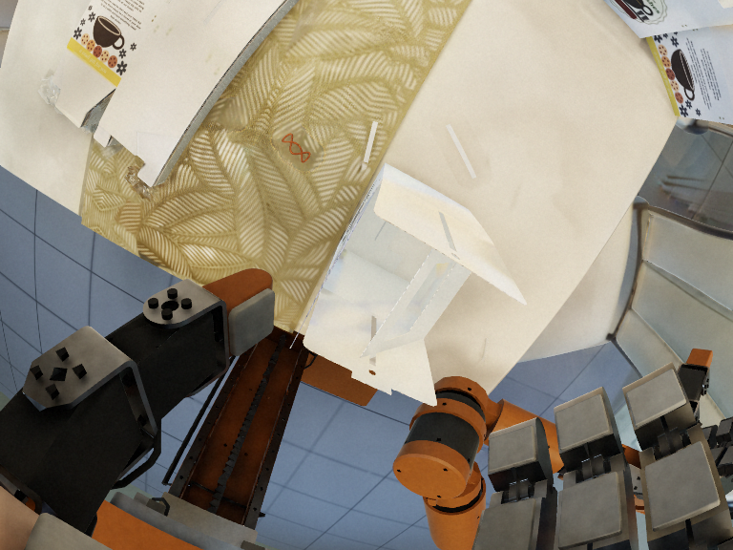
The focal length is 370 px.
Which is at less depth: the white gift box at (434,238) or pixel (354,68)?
I'd say the white gift box at (434,238).
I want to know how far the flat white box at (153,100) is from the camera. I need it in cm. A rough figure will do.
The depth is 31 cm.
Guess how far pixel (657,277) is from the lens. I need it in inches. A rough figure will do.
The camera is 23 in from pixel (657,277).
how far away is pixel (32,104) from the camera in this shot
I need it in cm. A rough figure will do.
The depth is 34 cm.
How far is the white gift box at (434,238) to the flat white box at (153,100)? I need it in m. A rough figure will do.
0.32 m
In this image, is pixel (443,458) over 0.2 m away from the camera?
Yes
